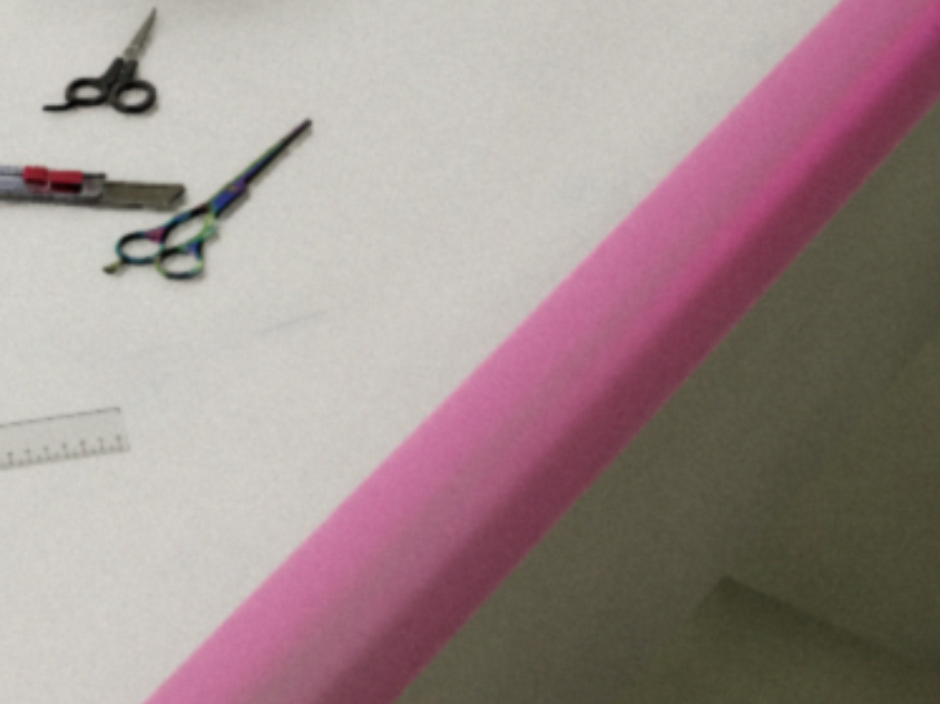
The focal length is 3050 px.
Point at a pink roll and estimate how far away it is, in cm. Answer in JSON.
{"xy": [637, 305], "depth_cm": 161.5}
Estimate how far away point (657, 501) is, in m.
2.047
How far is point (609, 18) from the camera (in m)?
1.990
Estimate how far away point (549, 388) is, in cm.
155.9
